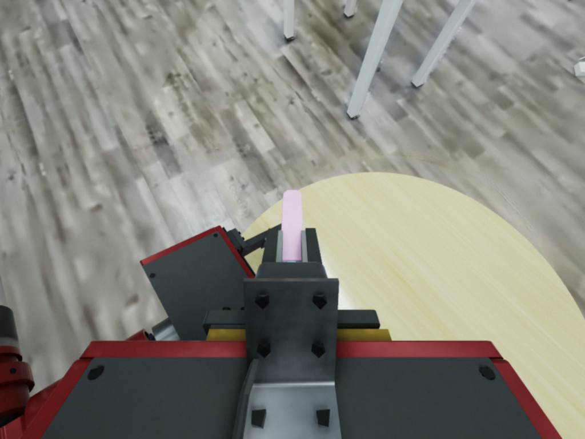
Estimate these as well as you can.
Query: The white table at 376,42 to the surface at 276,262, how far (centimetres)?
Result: about 117.3 centimetres
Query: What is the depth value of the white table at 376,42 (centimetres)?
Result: about 92.2 centimetres
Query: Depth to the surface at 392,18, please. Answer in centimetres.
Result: about 83.9 centimetres
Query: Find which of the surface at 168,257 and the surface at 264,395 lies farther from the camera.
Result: the surface at 168,257
